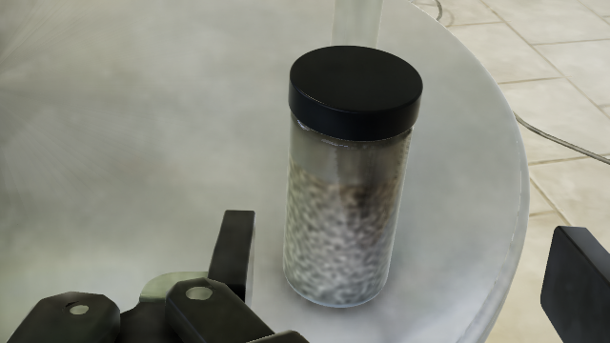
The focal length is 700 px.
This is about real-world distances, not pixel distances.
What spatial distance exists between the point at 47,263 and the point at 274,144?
126 millimetres

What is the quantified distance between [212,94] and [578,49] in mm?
1671

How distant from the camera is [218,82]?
40.1cm

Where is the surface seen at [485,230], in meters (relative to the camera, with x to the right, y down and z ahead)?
(0.081, 0.026, 0.316)

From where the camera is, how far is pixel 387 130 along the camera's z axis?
8.75 inches

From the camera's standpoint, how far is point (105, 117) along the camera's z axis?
0.37m

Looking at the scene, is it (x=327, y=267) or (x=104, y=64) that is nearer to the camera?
(x=327, y=267)

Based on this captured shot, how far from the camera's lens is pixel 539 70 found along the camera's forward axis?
5.702 feet

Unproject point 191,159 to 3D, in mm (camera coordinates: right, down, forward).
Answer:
(-55, -6, 342)

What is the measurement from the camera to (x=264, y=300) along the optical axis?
274 mm

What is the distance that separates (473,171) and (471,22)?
1.68 m

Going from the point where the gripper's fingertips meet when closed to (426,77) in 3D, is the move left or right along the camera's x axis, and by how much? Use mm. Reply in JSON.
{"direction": "right", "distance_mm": 50}

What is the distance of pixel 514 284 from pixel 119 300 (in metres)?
0.98

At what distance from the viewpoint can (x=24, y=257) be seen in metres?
0.28

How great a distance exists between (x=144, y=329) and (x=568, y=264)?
9.3 cm

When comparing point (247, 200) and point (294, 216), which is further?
point (247, 200)

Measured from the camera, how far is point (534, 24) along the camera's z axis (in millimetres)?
1952

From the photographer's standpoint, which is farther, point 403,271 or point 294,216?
point 403,271

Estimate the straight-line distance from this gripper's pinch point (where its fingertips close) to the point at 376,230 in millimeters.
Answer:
76

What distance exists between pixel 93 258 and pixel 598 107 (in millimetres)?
1544

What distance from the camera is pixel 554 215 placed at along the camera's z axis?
4.252 ft

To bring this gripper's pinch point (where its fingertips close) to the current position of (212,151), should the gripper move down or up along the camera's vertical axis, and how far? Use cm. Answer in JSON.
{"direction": "up", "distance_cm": 2.8}

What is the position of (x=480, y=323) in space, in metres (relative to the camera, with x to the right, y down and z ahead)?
(0.069, 0.059, 0.275)

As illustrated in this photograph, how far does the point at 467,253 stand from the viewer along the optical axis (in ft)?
0.99

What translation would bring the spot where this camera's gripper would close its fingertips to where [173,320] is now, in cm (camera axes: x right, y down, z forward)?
(-4.4, 0.7, -6.0)

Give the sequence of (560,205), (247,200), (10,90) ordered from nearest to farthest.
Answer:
(247,200) → (10,90) → (560,205)

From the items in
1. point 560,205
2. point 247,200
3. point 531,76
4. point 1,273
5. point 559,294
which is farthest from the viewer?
point 531,76
